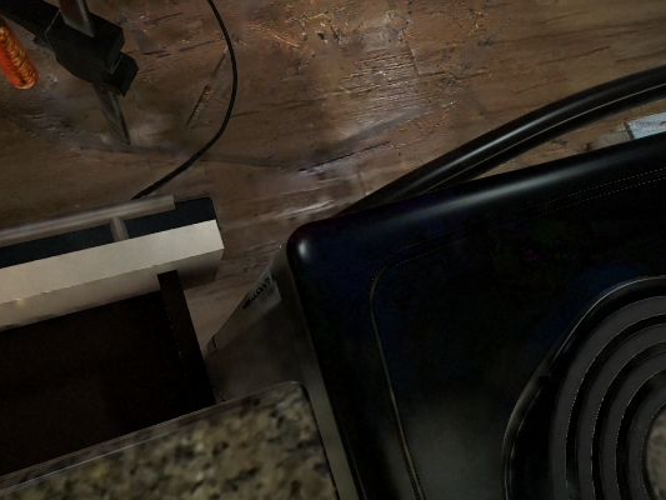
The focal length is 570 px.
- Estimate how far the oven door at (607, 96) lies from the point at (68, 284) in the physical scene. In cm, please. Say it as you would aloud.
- thirty-five centimetres
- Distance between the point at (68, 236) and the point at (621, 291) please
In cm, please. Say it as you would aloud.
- ninety-two centimetres
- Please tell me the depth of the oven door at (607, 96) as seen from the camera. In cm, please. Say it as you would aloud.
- thirty-eight centimetres
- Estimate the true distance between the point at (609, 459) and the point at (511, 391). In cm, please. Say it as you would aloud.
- five centimetres
